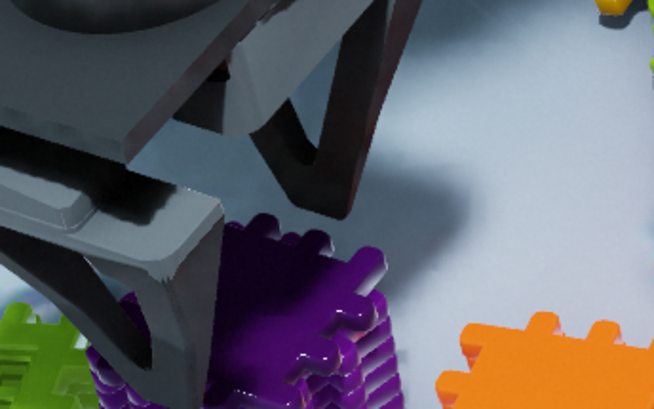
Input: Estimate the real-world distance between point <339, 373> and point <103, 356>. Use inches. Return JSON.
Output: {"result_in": 2.1}
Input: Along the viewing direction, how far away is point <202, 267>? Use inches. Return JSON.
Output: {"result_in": 29.2}
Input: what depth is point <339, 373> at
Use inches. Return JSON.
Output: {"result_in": 32.1}
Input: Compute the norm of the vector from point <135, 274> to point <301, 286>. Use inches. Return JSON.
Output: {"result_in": 3.8}
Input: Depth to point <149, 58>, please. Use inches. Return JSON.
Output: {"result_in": 28.4}
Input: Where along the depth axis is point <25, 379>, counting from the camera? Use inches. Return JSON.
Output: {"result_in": 33.5}
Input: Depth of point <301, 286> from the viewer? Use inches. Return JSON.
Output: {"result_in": 32.3}
